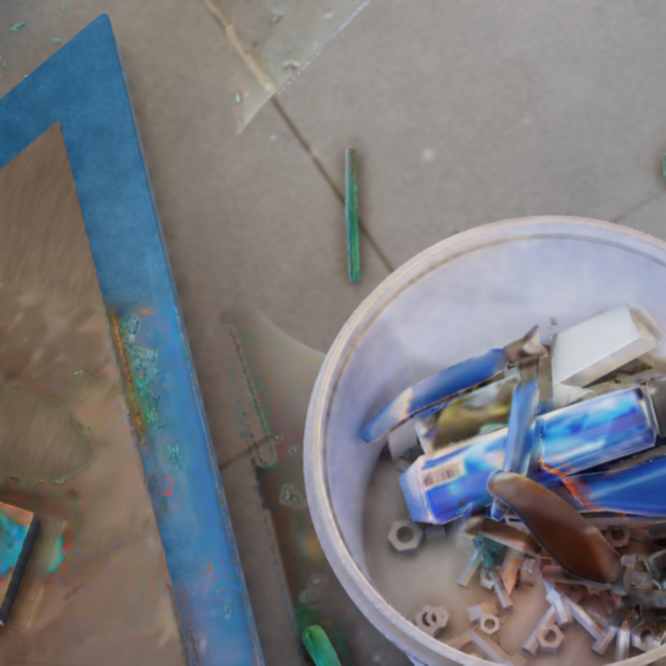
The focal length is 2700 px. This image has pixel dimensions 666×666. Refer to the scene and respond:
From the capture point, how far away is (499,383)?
127.4cm

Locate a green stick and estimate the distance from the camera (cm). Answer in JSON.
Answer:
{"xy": [352, 212], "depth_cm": 140.4}

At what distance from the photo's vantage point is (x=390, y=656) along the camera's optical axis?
133.3 cm

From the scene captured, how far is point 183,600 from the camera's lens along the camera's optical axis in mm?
1307

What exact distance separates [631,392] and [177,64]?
34.4 centimetres

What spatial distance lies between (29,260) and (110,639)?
0.658 ft

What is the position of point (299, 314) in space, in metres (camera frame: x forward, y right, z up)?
(1.394, -0.017, 0.010)

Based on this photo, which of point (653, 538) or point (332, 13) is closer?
point (653, 538)

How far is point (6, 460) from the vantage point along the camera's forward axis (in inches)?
52.33

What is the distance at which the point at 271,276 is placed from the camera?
1402 millimetres

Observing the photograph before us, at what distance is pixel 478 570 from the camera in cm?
127.7

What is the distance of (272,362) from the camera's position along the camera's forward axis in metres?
1.387

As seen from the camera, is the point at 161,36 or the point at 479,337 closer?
the point at 479,337

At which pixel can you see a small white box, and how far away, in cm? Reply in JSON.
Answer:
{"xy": [596, 343], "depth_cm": 126.0}

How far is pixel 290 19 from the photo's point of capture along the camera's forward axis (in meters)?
1.450

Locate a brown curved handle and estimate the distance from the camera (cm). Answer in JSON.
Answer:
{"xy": [589, 547], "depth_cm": 123.5}

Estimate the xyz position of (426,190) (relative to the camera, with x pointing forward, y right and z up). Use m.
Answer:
(1.412, 0.049, 0.075)

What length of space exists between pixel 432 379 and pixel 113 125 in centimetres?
24.5

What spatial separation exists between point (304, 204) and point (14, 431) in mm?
201

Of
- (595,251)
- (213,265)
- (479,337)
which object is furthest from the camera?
(213,265)
